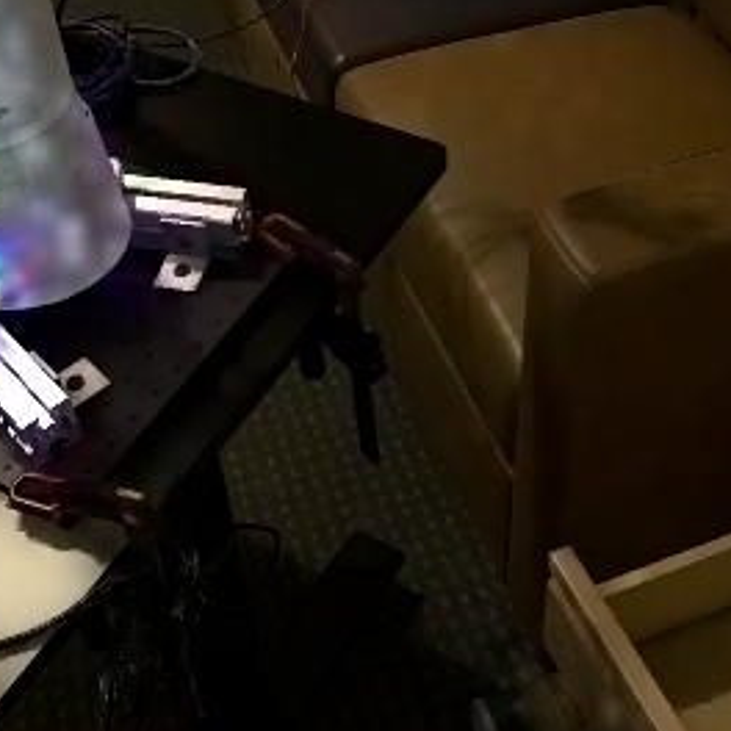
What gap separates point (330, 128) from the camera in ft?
3.502

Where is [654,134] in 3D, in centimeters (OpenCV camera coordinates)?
(34.3, -27.9, 147.5)

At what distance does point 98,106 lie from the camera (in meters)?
1.108

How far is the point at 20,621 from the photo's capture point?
2.526 ft

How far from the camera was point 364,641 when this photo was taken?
1582mm

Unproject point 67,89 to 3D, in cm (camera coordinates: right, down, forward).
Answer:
(-19.7, -18.1, 77.6)

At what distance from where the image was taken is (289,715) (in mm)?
1442

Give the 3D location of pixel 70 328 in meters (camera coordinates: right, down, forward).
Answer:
(-0.222, -0.028, 0.908)

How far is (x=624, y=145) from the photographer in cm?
146.1

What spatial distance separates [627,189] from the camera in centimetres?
105.8

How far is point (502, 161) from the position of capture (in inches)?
56.79

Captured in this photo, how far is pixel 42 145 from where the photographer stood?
77.2 cm
